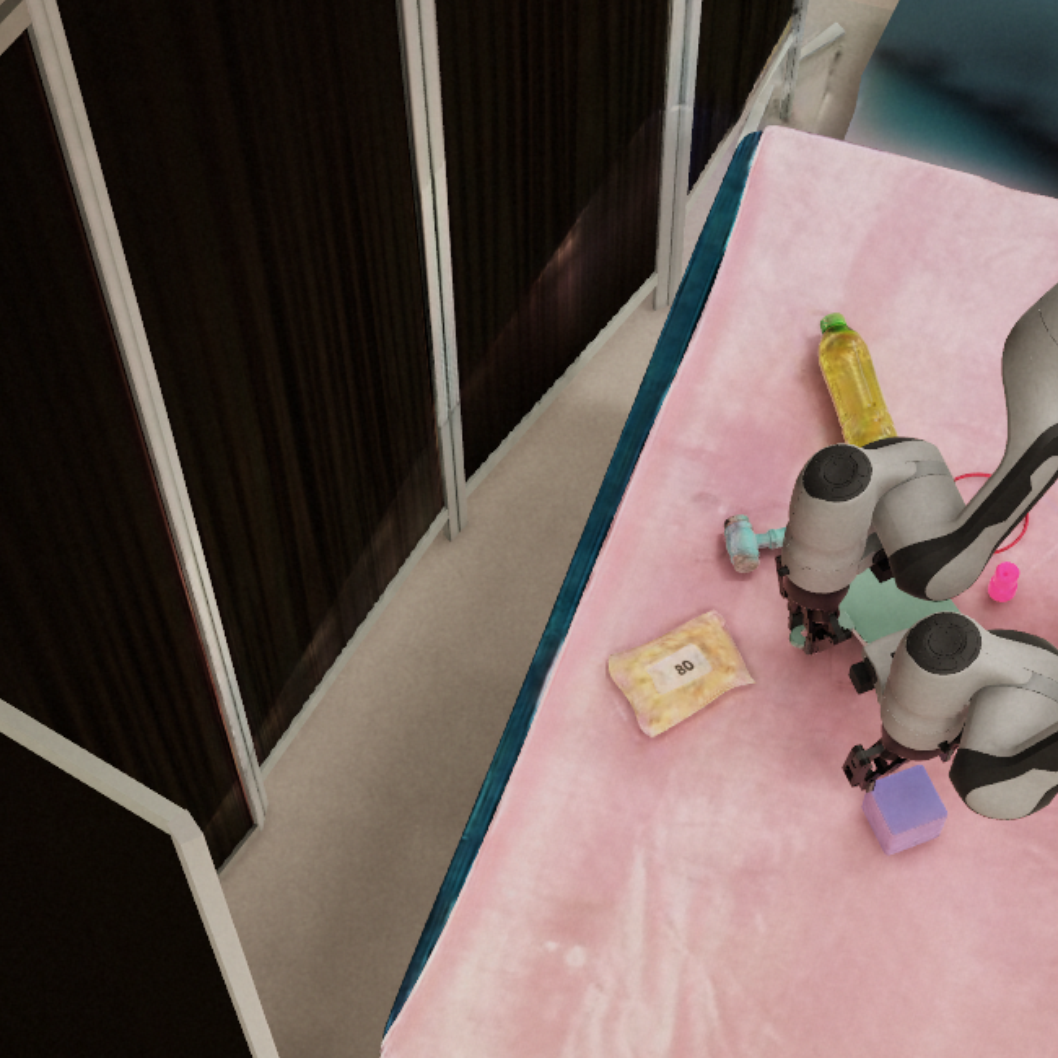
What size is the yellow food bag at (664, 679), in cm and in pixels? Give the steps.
Real size ≈ 14.4 cm
Edge pixels: (626, 698), (735, 646)
Size in the image = √((735 - 626)² + (698 - 646)²) = 121 px
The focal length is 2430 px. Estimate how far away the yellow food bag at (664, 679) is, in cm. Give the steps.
Depth = focal length × real size / size in the image = 2430 × 14.4 / 121 = 289.2 cm
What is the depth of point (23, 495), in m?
2.535
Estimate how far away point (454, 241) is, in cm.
324.0
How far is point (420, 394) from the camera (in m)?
3.426
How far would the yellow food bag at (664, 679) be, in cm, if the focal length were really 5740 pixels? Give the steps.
Depth = focal length × real size / size in the image = 5740 × 14.4 / 121 = 683.1 cm
